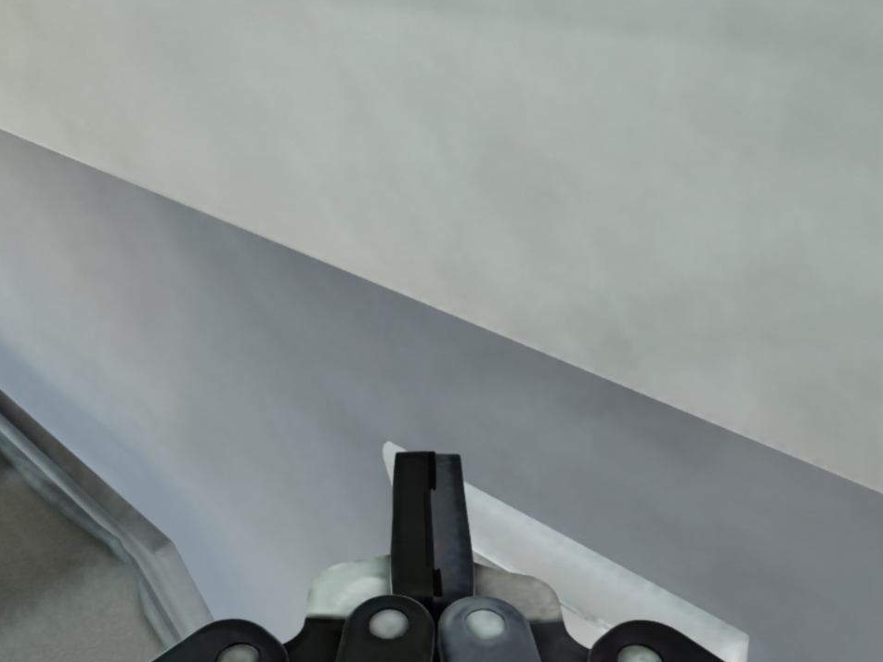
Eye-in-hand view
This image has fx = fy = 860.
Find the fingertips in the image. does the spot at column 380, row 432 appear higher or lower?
higher
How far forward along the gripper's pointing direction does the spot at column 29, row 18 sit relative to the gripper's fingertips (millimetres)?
100 mm
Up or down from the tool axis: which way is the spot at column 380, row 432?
down
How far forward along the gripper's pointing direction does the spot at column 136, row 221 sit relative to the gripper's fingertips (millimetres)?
180 mm
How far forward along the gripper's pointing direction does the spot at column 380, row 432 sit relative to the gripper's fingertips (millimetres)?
106 mm
